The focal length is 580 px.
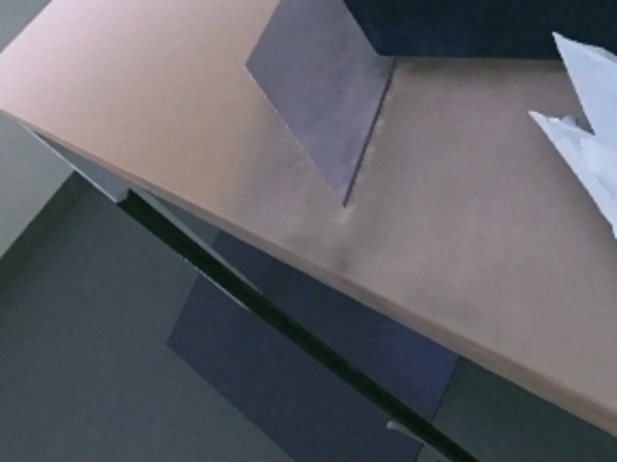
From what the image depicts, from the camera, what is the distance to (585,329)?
161 millimetres

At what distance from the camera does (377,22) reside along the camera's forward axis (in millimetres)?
250

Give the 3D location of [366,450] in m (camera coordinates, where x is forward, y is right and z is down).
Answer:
(0.996, 0.086, 0.341)

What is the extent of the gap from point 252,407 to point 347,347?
0.732 feet

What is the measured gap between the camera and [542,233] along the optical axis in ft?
0.599

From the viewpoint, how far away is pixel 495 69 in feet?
0.767

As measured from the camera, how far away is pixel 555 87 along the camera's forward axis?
0.212 m

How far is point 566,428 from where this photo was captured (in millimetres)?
864

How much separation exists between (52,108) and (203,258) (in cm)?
45.4

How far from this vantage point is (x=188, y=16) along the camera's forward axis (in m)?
0.483

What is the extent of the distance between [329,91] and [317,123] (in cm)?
2.2

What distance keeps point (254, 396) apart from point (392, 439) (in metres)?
0.310

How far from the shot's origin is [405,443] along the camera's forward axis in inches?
38.11

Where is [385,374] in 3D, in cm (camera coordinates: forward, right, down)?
(105.2, 12.5, 23.6)

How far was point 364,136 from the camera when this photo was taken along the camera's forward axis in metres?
0.250

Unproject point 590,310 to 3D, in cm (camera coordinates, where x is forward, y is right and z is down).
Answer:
(16.3, 7.2, 1.9)
